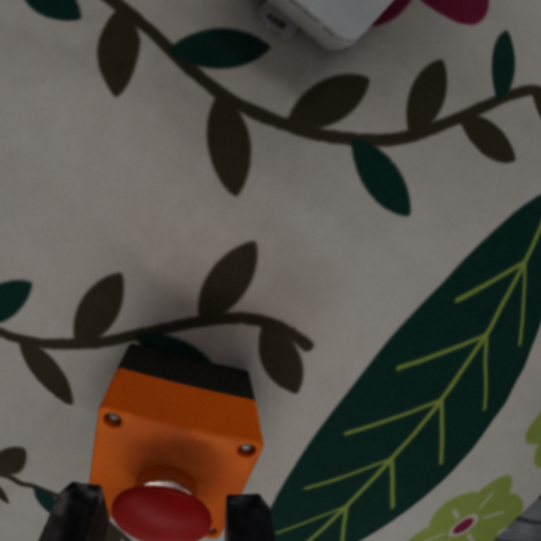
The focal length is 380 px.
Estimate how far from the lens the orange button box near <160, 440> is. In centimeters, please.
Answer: 14.6 centimeters
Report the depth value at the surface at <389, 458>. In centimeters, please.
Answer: 25.3 centimeters
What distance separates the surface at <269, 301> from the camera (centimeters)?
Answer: 20.2 centimeters
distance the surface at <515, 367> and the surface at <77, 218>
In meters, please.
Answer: 0.317 meters
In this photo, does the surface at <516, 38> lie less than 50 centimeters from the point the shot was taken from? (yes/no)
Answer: Yes
